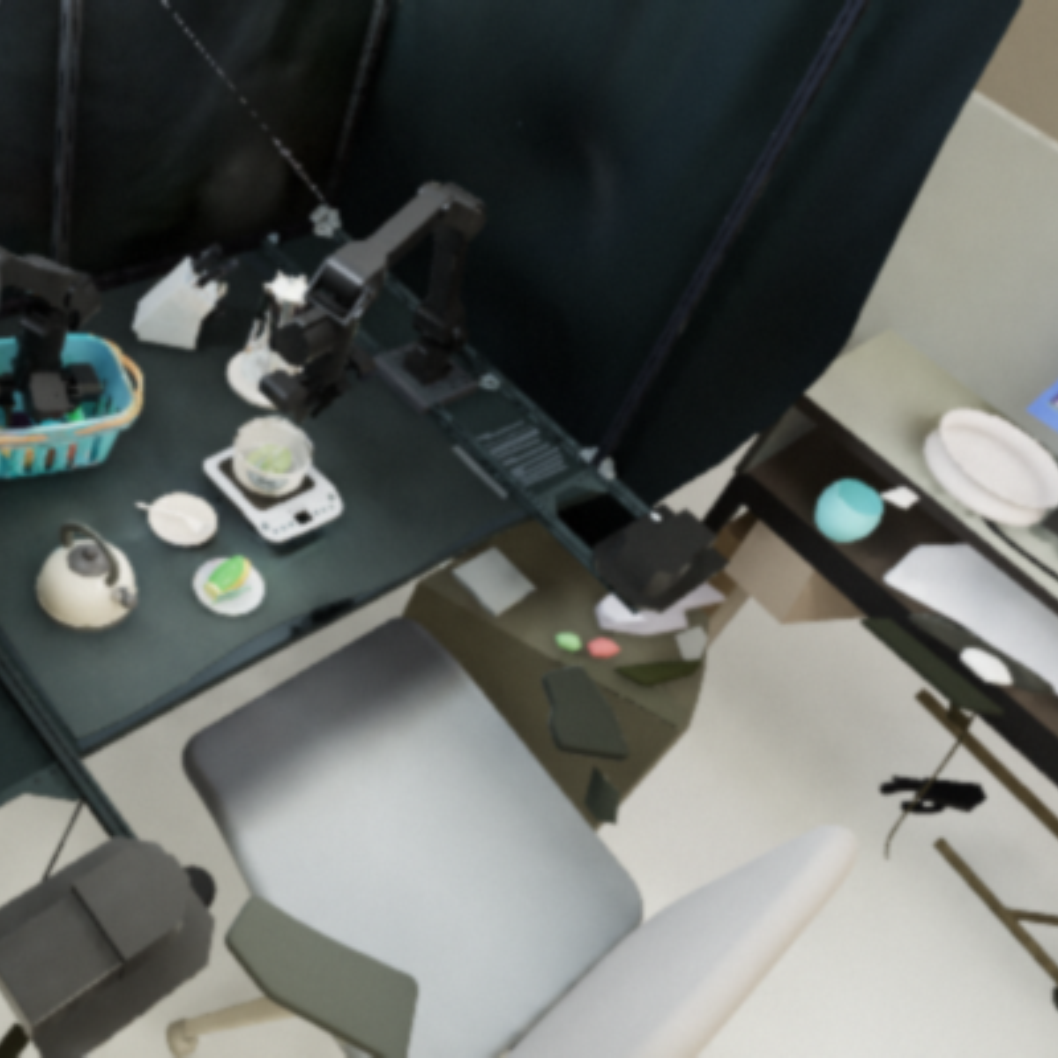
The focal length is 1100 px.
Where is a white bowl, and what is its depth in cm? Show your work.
Location: (979, 448)
Edges: (943, 418), (1041, 516)
Size in the image = sqrt((1041 - 943)**2 + (516 - 418)**2) = 139 px
Physical size ~ 21.6 cm
Distance from the camera = focal length * physical size / size in the image = 1100 * 21.6 / 139 = 170.9 cm
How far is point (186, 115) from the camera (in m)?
1.76
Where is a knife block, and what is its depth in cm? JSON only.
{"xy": [165, 305], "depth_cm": 176.2}
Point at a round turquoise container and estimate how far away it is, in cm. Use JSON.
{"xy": [860, 509], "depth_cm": 199.3}
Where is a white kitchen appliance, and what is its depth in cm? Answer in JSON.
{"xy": [316, 509], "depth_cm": 163.9}
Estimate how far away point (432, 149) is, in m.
1.92
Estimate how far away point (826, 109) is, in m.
1.44
